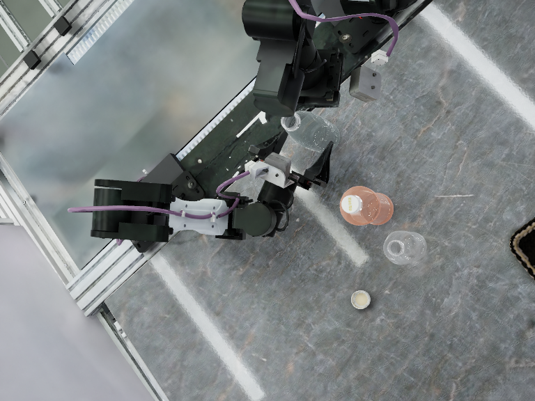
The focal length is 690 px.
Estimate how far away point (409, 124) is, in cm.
130.0
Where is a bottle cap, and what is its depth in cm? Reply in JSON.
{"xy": [359, 302], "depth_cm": 130.4}
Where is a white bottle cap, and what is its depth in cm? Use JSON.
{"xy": [350, 204], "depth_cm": 110.6}
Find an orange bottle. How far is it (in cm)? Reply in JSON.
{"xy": [382, 208], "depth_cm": 120.5}
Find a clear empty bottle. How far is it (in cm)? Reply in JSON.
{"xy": [413, 243], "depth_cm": 115.1}
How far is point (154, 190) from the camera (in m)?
1.05
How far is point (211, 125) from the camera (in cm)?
145.3
